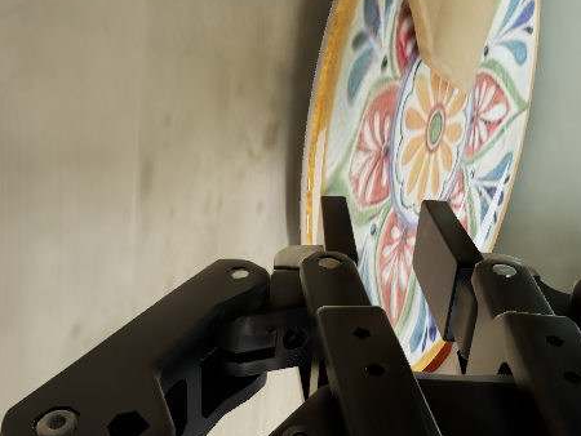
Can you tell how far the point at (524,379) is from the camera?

9.2 cm

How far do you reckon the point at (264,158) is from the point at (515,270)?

9.8 cm

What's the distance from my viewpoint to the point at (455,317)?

13.9 cm

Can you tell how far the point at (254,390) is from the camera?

12.5 cm

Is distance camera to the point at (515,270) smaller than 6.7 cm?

no

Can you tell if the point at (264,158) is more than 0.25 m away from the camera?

no

